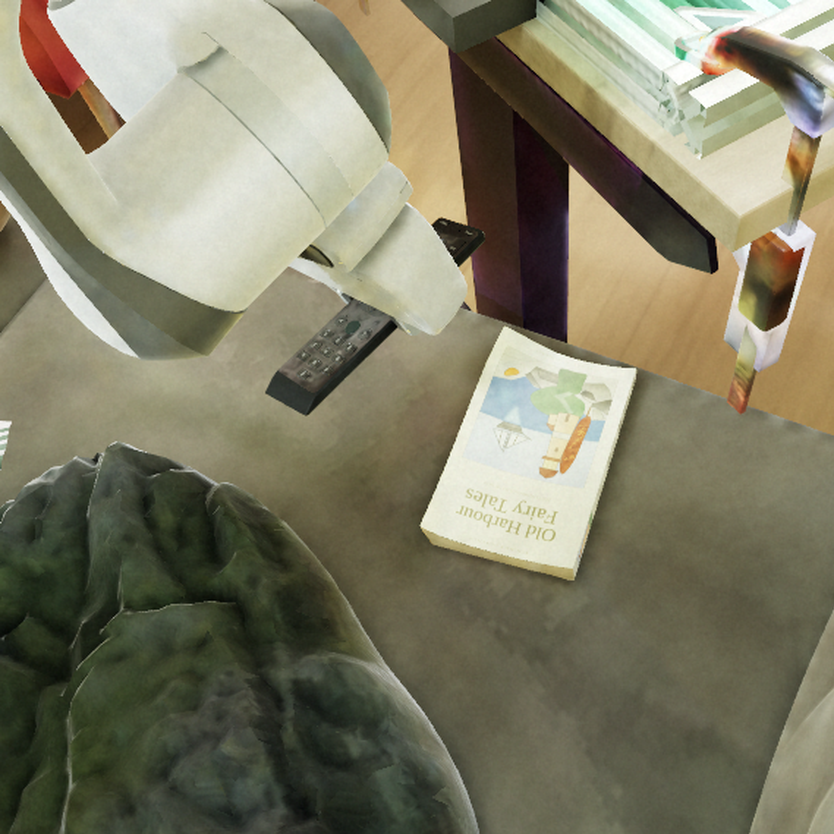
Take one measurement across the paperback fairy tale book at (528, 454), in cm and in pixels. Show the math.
Physical span ~ 12.6 cm
Endpoints: (458, 432), (605, 479)
Span in the image = sqrt((605 - 458)**2 + (479 - 432)**2) = 154 px
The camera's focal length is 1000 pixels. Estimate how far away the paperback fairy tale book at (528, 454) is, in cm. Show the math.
Distance from the camera = focal length * physical span / span in the image = 1000 * 12.6 / 154 = 81.8 cm
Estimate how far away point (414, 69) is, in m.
1.82
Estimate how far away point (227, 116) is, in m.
0.43
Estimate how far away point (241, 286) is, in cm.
46.1
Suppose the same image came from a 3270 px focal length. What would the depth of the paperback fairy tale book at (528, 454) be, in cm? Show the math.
Distance from the camera = focal length * physical span / span in the image = 3270 * 12.6 / 154 = 267.5 cm
